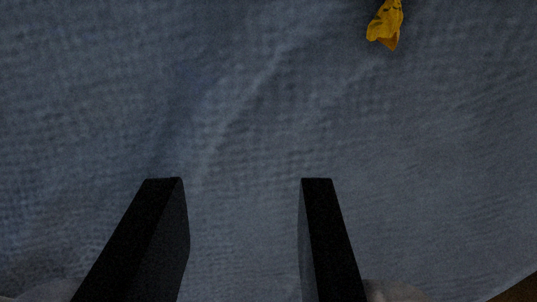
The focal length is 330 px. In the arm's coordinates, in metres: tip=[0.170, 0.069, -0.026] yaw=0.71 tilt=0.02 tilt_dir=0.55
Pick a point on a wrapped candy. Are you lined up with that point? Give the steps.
Wrapped candy: at (384, 22)
Going straight down, the gripper lands at: (249, 113)
Error right in the picture ≈ 0.045 m
Error up in the picture ≈ 0.035 m
Picture right, in the arm's axes = (cos(yaw), sin(yaw)) = (cos(0.71), sin(0.71)) = (0.758, 0.652)
Picture up, in the arm's axes = (-sin(yaw), cos(yaw)) = (-0.652, 0.758)
Move = error right × picture right + error up × picture up = 0.045 × (0.758, 0.652) + 0.035 × (-0.652, 0.758) = (0.011, 0.056) m
Target = tip + move = (0.170, 0.069) + (0.011, 0.056) = (0.181, 0.125) m
Length of the move = √(0.011² + 0.056²) = 0.057 m
Lined up (within 0.02 m)? 0.057 ≥ 0.02, so no
